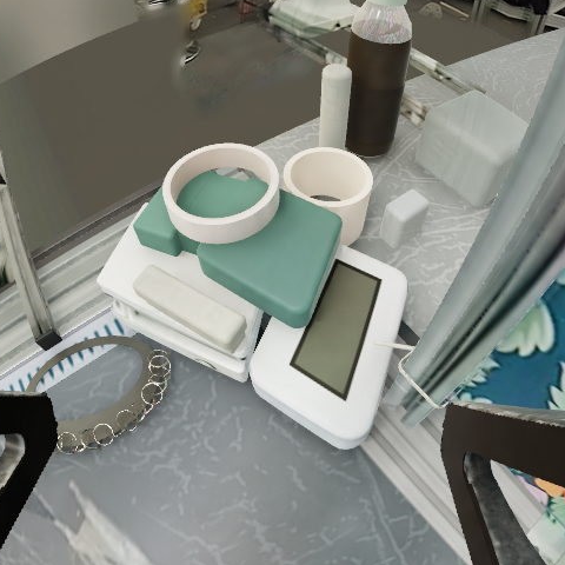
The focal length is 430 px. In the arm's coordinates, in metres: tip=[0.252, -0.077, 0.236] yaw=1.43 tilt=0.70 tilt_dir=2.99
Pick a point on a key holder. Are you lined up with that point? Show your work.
Key holder: pixel (75, 433)
Going straight down, the gripper lands at: (278, 496)
Offset right in the image ≈ -0.163 m
Offset up in the image ≈ 0.033 m
Image right, in the arm's axes = (cos(yaw), sin(yaw)) = (cos(1.43), sin(1.43)) = (0.140, 0.990)
Image up, in the arm's axes = (-sin(yaw), cos(yaw)) = (-0.990, 0.140)
Move = offset right * image right + offset up * image up = -0.163 * (0.140, 0.990) + 0.033 * (-0.990, 0.140) = (-0.055, -0.157) m
New position = tip + move = (0.252, -0.077) + (-0.055, -0.157) = (0.197, -0.234) m
Length of the move = sqrt((-0.055)^2 + (-0.157)^2) = 0.166 m
Lined up (within 0.02 m)? 0.166 >= 0.02, so no
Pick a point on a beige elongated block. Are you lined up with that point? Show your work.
Beige elongated block: pixel (198, 316)
Going straight down, the gripper lands at: (278, 496)
Offset right in the image ≈ -0.053 m
Offset up in the image ≈ 0.109 m
Image right, in the arm's axes = (cos(yaw), sin(yaw)) = (cos(1.43), sin(1.43)) = (0.140, 0.990)
Image up, in the arm's axes = (-sin(yaw), cos(yaw)) = (-0.990, 0.140)
Move = offset right * image right + offset up * image up = -0.053 * (0.140, 0.990) + 0.109 * (-0.990, 0.140) = (-0.115, -0.037) m
New position = tip + move = (0.252, -0.077) + (-0.115, -0.037) = (0.137, -0.114) m
Length of the move = sqrt((-0.115)^2 + (-0.037)^2) = 0.121 m
Lined up (within 0.02 m)? 0.121 >= 0.02, so no
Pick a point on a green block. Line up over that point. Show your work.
Green block: pixel (288, 283)
Going straight down, the gripper lands at: (278, 496)
Offset right in the image ≈ 0.007 m
Offset up in the image ≈ 0.135 m
Image right, in the arm's axes = (cos(yaw), sin(yaw)) = (cos(1.43), sin(1.43)) = (0.140, 0.990)
Image up, in the arm's axes = (-sin(yaw), cos(yaw)) = (-0.990, 0.140)
Move = offset right * image right + offset up * image up = 0.007 * (0.140, 0.990) + 0.135 * (-0.990, 0.140) = (-0.133, 0.026) m
New position = tip + move = (0.252, -0.077) + (-0.133, 0.026) = (0.119, -0.051) m
Length of the move = sqrt((-0.133)^2 + 0.026^2) = 0.136 m
Lined up already (within 0.02 m)? 0.136 >= 0.02, so no
